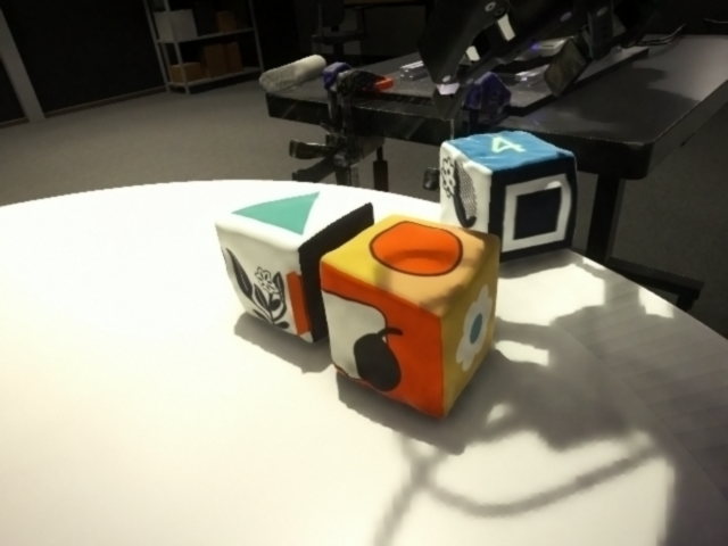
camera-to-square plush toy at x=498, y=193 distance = 36.8 cm
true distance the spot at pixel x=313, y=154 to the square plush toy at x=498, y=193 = 40.6 cm
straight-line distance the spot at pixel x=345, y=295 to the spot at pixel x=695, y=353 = 21.3 cm
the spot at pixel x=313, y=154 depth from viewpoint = 71.8 cm
